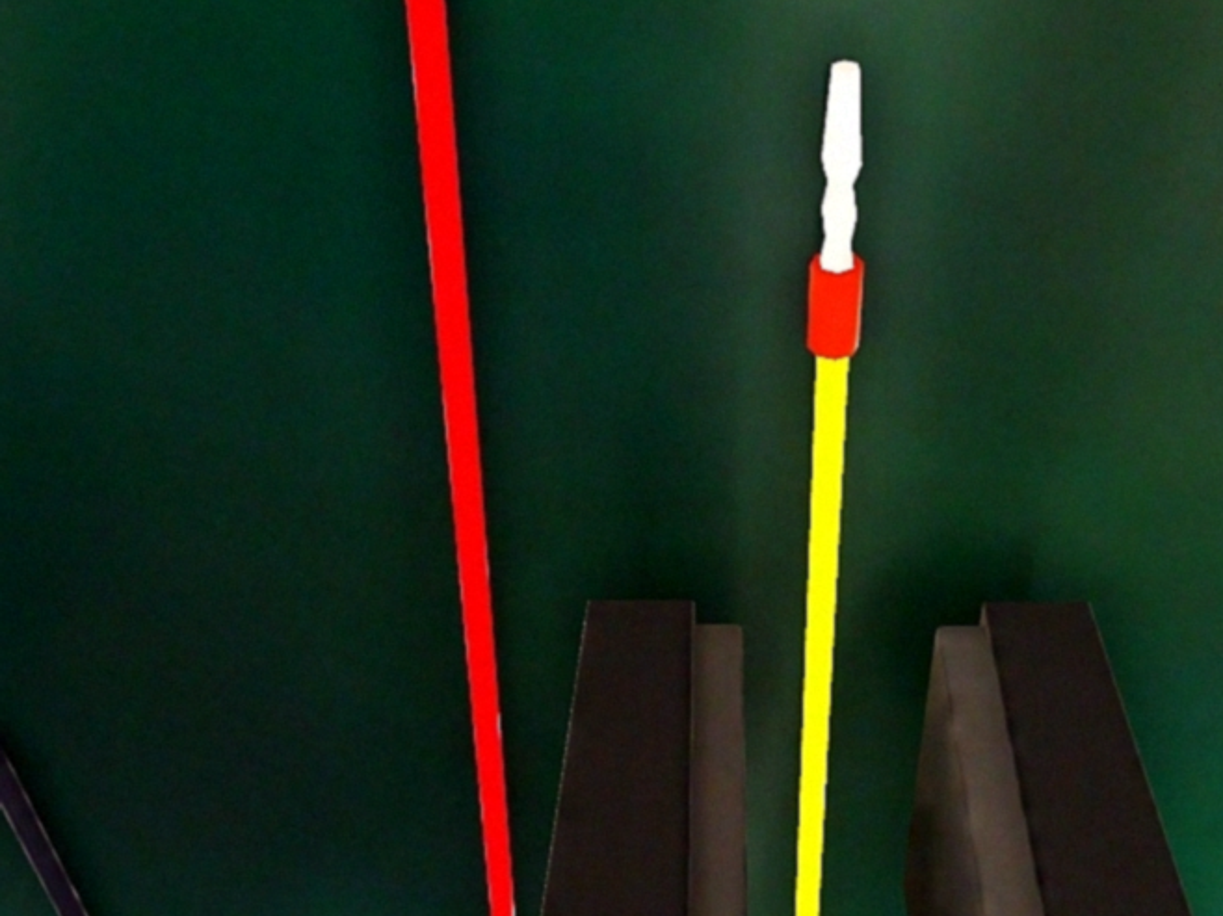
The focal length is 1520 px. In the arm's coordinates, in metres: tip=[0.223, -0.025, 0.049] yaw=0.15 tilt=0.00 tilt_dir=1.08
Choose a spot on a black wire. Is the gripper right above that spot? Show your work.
Black wire: pixel (23, 822)
Going straight down, the gripper lands at: (822, 676)
Offset right in the picture: about -0.063 m
Offset up in the picture: about -0.017 m
Picture right, in the arm's axes = (cos(yaw), sin(yaw)) = (cos(0.15), sin(0.15)) = (0.989, 0.149)
Picture up, in the arm's axes = (-sin(yaw), cos(yaw)) = (-0.149, 0.989)
Move = offset right * picture right + offset up * picture up = -0.063 * (0.989, 0.149) + (-0.017) * (-0.149, 0.989) = (-0.060, -0.026) m
New position = tip + move = (0.223, -0.025) + (-0.060, -0.026) = (0.163, -0.051) m
Length of the move = sqrt((-0.060)^2 + (-0.026)^2) = 0.065 m
Lined up (within 0.02 m)? 0.065 >= 0.02, so no
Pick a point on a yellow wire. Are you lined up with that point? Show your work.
Yellow wire: pixel (841, 290)
Going straight down, the gripper lands at: (822, 676)
Offset right in the picture: about 0.000 m
Offset up in the picture: about 0.032 m
Picture right, in the arm's axes = (cos(yaw), sin(yaw)) = (cos(0.15), sin(0.15)) = (0.989, 0.149)
Picture up, in the arm's axes = (-sin(yaw), cos(yaw)) = (-0.149, 0.989)
Move = offset right * picture right + offset up * picture up = 0.000 * (0.989, 0.149) + 0.032 * (-0.149, 0.989) = (-0.005, 0.032) m
New position = tip + move = (0.223, -0.025) + (-0.005, 0.032) = (0.218, 0.007) m
Length of the move = sqrt((-0.005)^2 + 0.032^2) = 0.032 m
Lined up (within 0.02 m)? 0.032 >= 0.02, so no
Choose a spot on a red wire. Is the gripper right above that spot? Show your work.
Red wire: pixel (437, 196)
Going straight down, the gripper lands at: (822, 676)
Offset right in the picture: about -0.024 m
Offset up in the picture: about 0.038 m
Picture right, in the arm's axes = (cos(yaw), sin(yaw)) = (cos(0.15), sin(0.15)) = (0.989, 0.149)
Picture up, in the arm's axes = (-sin(yaw), cos(yaw)) = (-0.149, 0.989)
Move = offset right * picture right + offset up * picture up = -0.024 * (0.989, 0.149) + 0.038 * (-0.149, 0.989) = (-0.029, 0.034) m
New position = tip + move = (0.223, -0.025) + (-0.029, 0.034) = (0.194, 0.009) m
Length of the move = sqrt((-0.029)^2 + 0.034^2) = 0.045 m
Lined up (within 0.02 m)? 0.045 >= 0.02, so no
